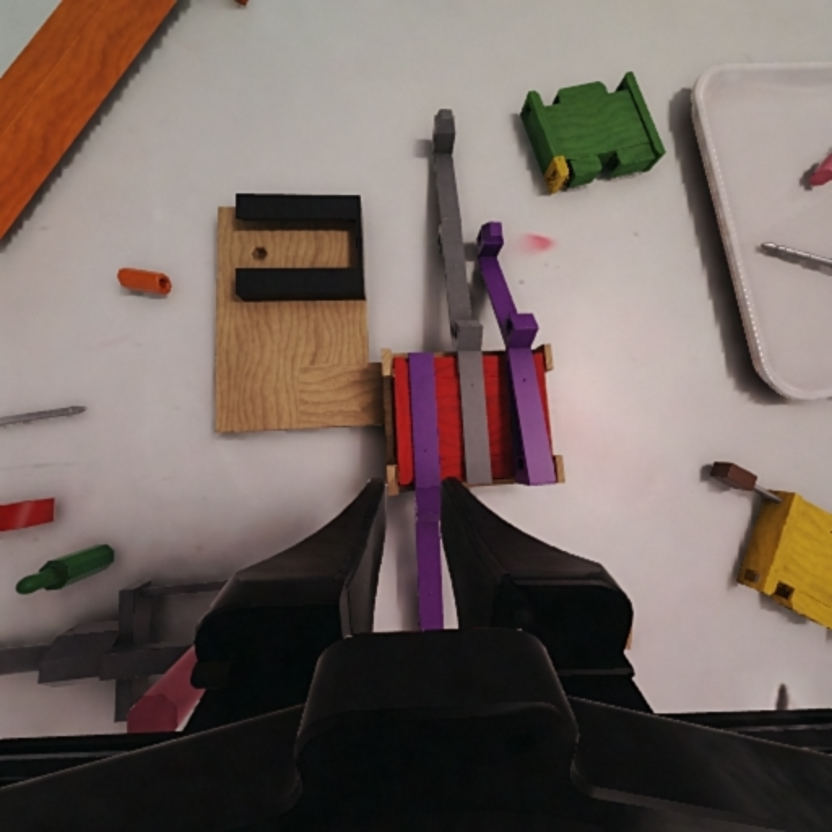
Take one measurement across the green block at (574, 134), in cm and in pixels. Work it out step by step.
True span ≈ 8.8 cm
Edges: (531, 145), (651, 116)
Span in pixels = sqrt((651 - 531)^2 + (145 - 116)^2) = 123 px
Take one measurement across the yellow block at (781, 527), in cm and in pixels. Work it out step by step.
True span ≈ 6.8 cm
Edges: (751, 588), (798, 494)
Span in pixels = sqrt((798 - 751)^2 + (588 - 494)^2) = 105 px
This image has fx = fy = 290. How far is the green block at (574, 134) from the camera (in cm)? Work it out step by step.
Depth = focal length * true span / span in pixels = 290 * 8.8 / 123 = 20.7 cm
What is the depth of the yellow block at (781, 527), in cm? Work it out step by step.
Depth = focal length * true span / span in pixels = 290 * 6.8 / 105 = 18.8 cm
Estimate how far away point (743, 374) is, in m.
0.211
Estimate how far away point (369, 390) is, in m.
0.179
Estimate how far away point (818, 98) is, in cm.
23.6
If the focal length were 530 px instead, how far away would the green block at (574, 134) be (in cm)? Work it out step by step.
Depth = focal length * true span / span in pixels = 530 * 8.8 / 123 = 37.9 cm
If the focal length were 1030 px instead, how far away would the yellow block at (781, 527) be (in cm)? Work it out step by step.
Depth = focal length * true span / span in pixels = 1030 * 6.8 / 105 = 66.7 cm
